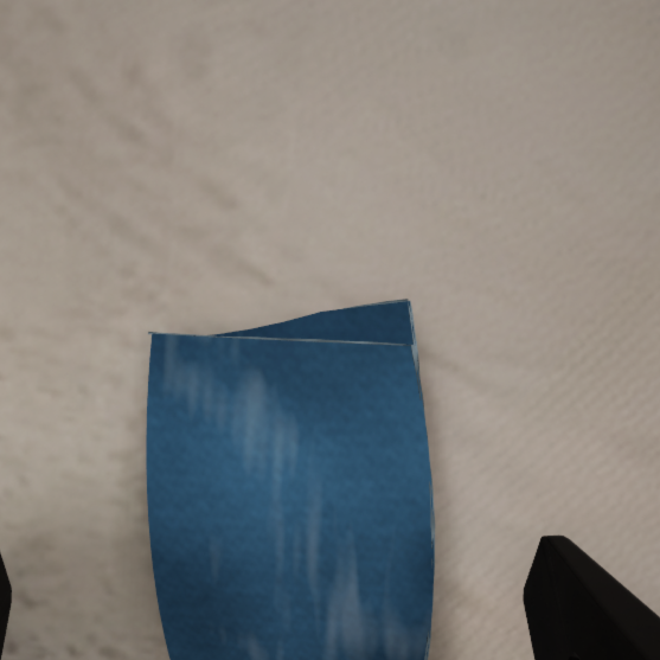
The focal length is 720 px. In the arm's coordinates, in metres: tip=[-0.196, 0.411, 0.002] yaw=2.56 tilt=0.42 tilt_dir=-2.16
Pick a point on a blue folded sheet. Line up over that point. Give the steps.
Blue folded sheet: at (283, 557)
Going straight down, the gripper lands at: (264, 474)
Gap right in the image ≈ 0.004 m
Gap up in the image ≈ -0.015 m
Image right, in the arm's axes = (cos(yaw), sin(yaw)) = (cos(2.56), sin(2.56)) = (-0.836, 0.549)
Image up, in the arm's axes = (-sin(yaw), cos(yaw)) = (-0.549, -0.836)
Move = gap right * image right + gap up * image up = 0.004 * (-0.836, 0.549) + (-0.015) * (-0.549, -0.836) = (0.005, 0.015) m
New position = tip + move = (-0.196, 0.411) + (0.005, 0.015) = (-0.191, 0.426) m
Distance to move = sqrt(0.005^2 + 0.015^2) = 0.016 m
Lined up already (within 0.02 m)? 0.016 < 0.02, so yes
